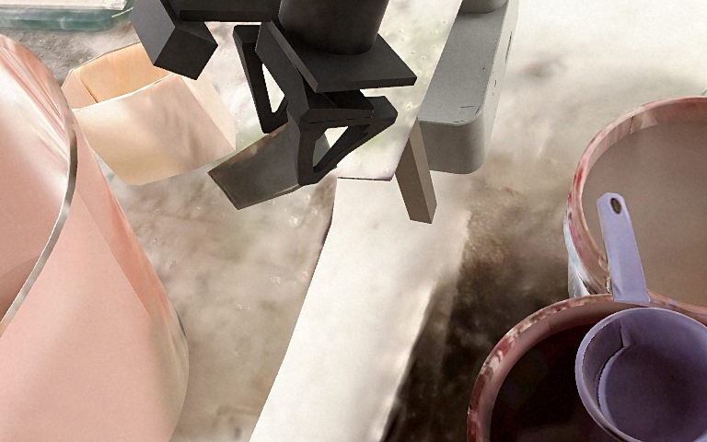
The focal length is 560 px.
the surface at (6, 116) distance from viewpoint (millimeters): 311
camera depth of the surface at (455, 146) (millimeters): 1115
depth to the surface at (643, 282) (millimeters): 607
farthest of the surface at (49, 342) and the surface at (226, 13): surface at (226, 13)
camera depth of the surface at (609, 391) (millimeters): 628
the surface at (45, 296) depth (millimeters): 207
